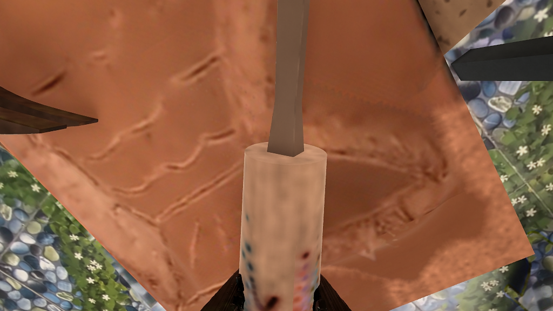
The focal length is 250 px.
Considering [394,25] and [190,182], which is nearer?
[394,25]

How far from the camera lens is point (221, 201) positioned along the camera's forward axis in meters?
0.112

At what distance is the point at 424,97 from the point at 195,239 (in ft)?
0.388

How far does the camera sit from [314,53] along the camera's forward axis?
9.3 centimetres

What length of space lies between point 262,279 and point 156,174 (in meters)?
0.071

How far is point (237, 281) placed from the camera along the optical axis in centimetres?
7.0

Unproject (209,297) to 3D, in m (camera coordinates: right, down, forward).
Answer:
(-0.035, 0.075, 0.129)

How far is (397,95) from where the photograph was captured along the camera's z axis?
0.316 feet

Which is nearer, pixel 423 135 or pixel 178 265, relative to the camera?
pixel 423 135

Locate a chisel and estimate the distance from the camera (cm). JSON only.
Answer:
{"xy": [280, 245], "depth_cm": 6.1}

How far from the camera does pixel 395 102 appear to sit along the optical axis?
97 mm

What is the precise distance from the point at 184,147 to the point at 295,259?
69 mm

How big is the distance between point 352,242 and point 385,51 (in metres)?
0.084

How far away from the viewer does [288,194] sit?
0.188 ft

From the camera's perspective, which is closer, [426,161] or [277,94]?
[277,94]

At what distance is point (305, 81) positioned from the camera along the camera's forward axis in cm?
9.6

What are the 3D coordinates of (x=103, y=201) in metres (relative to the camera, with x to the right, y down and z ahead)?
(-0.083, 0.022, 0.117)

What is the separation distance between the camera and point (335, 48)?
92 millimetres
